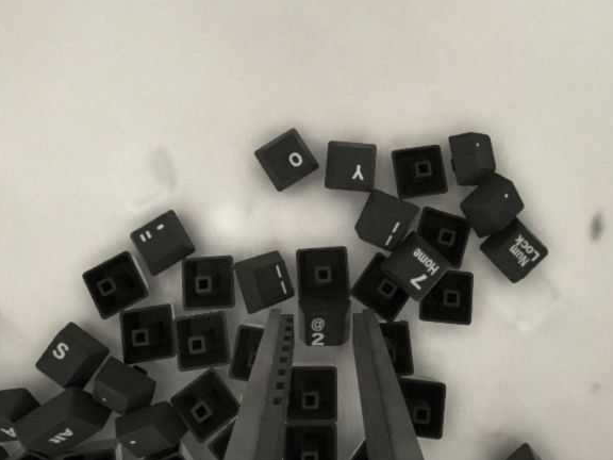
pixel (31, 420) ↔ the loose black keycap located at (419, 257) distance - 14 centimeters.
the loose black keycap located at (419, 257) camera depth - 11 centimeters.
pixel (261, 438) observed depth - 6 centimeters.
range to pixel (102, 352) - 12 centimeters.
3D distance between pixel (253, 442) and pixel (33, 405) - 10 centimeters.
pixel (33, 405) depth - 12 centimeters.
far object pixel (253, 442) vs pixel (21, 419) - Pixel (21, 419).
